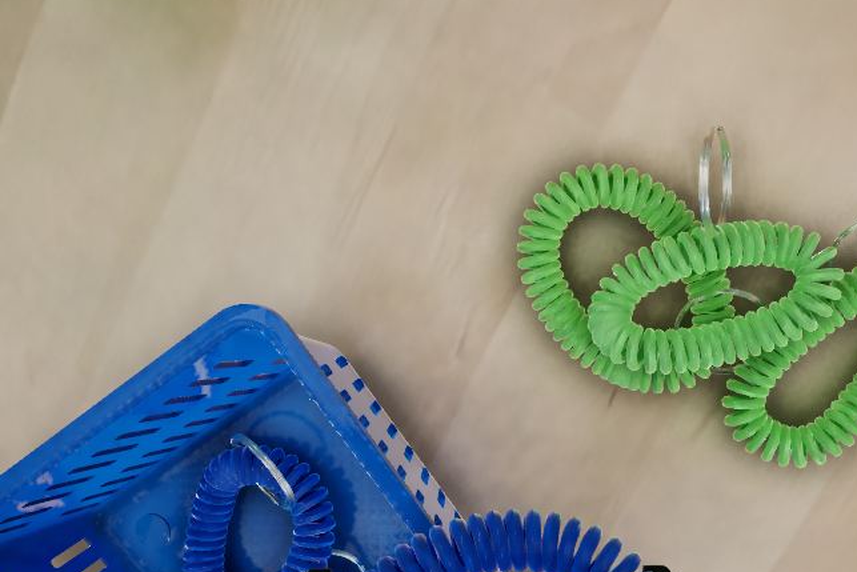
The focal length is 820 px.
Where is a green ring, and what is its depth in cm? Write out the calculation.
Position in the image: (612, 302)
Opposite edges: (663, 241), (798, 339)
Apparent size = sqrt((798 - 663)**2 + (339 - 241)**2) = 167 px
Physical size ~ 3.8 cm
Depth = focal length * physical size / apparent size = 820 * 3.8 / 167 = 18.7 cm
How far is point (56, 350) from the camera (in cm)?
22.8
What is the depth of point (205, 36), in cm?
20.8
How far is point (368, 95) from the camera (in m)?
0.207
